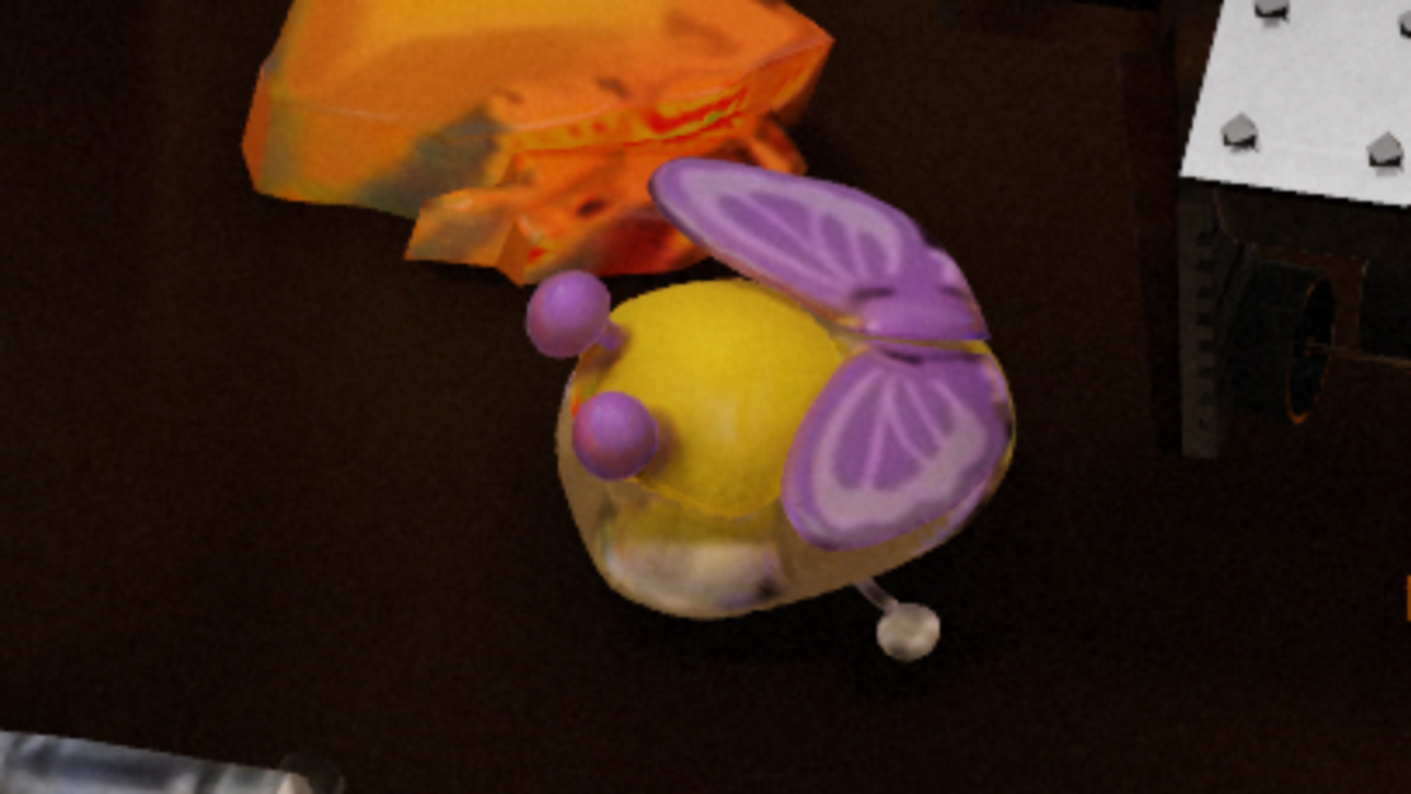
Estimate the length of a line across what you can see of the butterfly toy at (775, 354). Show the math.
True size ~ 5.7 cm
Opposite edges: (723, 616), (811, 177)
Size in the image = sqrt((811 - 723)**2 + (616 - 177)**2) = 448 px
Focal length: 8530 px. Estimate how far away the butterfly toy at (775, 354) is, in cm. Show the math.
Depth = focal length * true size / size in the image = 8530 * 5.7 / 448 = 108.5 cm
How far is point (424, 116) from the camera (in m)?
1.098
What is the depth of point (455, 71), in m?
1.102
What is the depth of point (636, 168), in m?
1.093
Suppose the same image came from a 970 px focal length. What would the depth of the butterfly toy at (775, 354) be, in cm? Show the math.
Depth = focal length * true size / size in the image = 970 * 5.7 / 448 = 12.3 cm
